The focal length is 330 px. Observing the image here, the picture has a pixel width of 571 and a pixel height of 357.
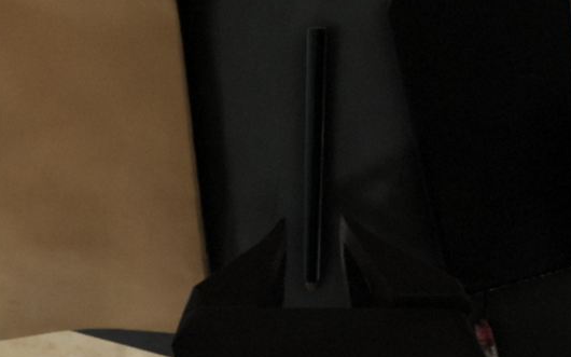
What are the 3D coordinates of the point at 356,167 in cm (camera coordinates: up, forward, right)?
(0.6, 17.7, 3.9)

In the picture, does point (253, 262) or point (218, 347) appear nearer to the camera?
point (218, 347)

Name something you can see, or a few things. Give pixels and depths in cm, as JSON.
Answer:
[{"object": "dark pencil", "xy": [315, 111], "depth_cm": 16.2}, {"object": "black phone", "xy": [510, 175], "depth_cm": 16.4}]

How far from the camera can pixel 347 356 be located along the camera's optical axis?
0.070m

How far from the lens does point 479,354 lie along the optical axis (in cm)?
6.6

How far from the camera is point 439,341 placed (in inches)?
2.73

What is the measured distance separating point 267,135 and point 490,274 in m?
0.148

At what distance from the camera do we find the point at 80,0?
0.155 metres

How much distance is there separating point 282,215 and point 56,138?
118 mm

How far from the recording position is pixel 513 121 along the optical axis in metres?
0.157

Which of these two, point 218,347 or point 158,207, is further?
point 158,207

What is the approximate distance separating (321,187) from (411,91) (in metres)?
0.065

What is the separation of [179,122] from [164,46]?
0.034m

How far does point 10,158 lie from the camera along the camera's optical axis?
161 millimetres

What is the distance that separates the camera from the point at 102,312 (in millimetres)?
193

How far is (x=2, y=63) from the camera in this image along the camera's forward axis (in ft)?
0.524

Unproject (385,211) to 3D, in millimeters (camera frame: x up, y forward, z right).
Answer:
(-19, 182, 57)

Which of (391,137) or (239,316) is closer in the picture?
(239,316)
